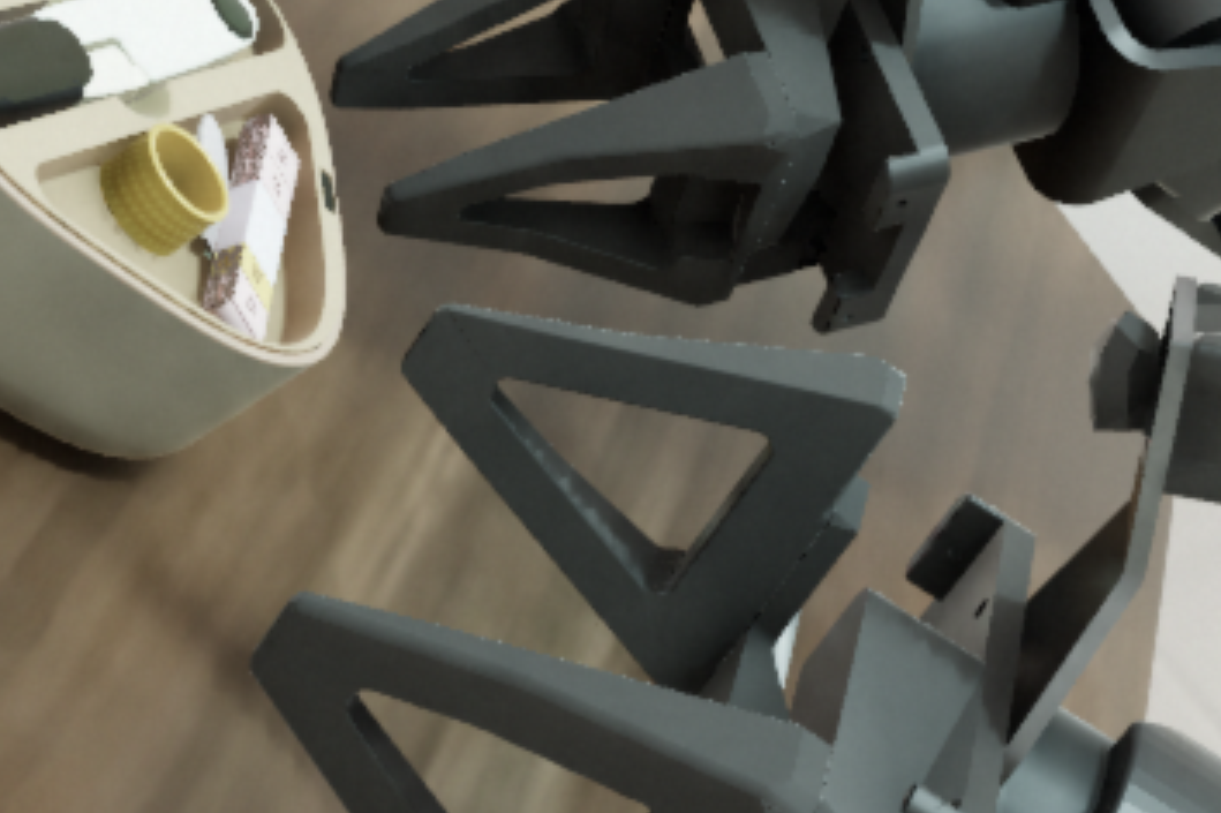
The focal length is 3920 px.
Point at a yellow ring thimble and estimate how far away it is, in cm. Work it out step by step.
Position in the image: (160, 198)
Endpoints: (131, 144), (197, 235)
Apparent span = √((197 - 131)² + (235 - 144)²) = 112 px
Actual span ≈ 1.9 cm
Distance = focal length × actual span / apparent span = 3920 × 1.9 / 112 = 66.5 cm
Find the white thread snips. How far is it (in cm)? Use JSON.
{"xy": [112, 36], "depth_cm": 68.3}
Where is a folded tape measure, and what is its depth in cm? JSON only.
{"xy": [247, 254], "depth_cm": 68.5}
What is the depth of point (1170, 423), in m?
0.566
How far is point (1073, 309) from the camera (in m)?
1.199
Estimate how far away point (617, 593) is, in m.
0.664
